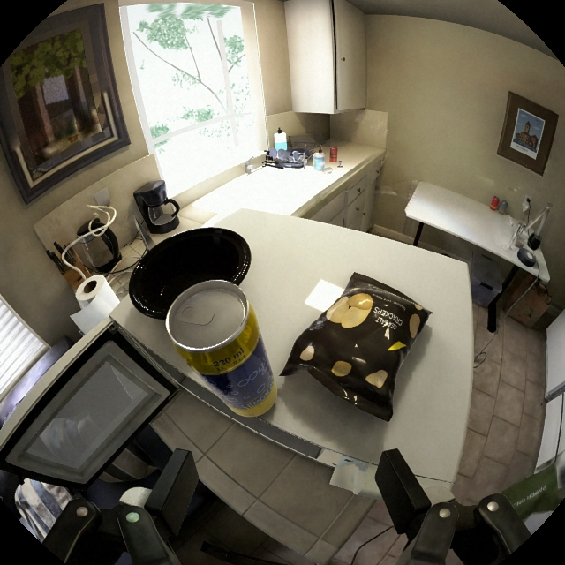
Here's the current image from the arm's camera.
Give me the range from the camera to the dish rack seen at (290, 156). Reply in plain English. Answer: From the lens, the dish rack seen at (290, 156) is about 146.4 cm away.
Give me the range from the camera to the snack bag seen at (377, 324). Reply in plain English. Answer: From the lens, the snack bag seen at (377, 324) is about 23.2 cm away.
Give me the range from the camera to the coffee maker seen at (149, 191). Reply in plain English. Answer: From the lens, the coffee maker seen at (149, 191) is about 91.3 cm away.
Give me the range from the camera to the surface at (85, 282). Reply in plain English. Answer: From the lens, the surface at (85, 282) is about 43.5 cm away.
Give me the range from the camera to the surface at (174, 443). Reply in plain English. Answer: From the lens, the surface at (174, 443) is about 44.2 cm away.
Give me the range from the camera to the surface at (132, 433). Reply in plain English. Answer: From the lens, the surface at (132, 433) is about 42.0 cm away.
